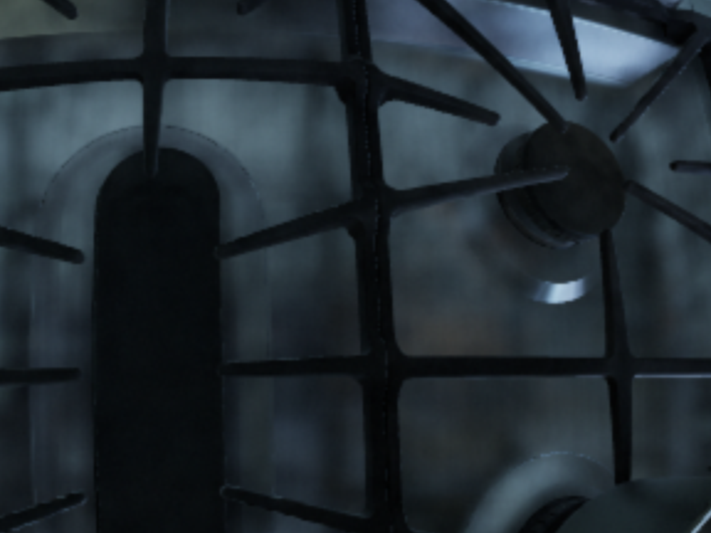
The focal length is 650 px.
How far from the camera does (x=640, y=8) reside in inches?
15.79

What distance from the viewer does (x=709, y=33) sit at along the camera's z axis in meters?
0.41

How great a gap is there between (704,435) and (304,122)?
0.34 meters

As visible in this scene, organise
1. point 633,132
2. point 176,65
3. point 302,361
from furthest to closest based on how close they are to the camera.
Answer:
point 633,132, point 176,65, point 302,361

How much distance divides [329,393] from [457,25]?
22.1 cm

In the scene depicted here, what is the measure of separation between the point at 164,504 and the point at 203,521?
0.02 meters

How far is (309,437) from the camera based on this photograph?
13.62 inches

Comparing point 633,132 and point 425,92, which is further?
point 633,132

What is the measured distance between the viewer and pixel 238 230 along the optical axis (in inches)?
13.75

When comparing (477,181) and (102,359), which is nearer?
(102,359)

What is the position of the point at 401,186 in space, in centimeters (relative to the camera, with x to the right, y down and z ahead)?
(2.8, -5.0, 39.7)

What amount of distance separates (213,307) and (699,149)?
14.30 inches

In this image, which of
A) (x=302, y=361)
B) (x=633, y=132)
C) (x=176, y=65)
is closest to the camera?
(x=302, y=361)

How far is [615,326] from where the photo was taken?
0.33 m

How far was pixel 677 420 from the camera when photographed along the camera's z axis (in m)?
0.41

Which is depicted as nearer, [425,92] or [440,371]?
[440,371]

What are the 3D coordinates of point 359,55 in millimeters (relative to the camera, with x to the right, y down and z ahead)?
(4, -113, 333)

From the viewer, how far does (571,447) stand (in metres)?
0.39

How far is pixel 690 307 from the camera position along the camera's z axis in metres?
0.42

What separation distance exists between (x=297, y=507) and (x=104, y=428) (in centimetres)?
10.4

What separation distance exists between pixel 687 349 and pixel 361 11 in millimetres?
310

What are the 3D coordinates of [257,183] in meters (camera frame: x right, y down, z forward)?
(-0.056, -0.049, 0.374)

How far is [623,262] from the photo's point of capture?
42.8cm
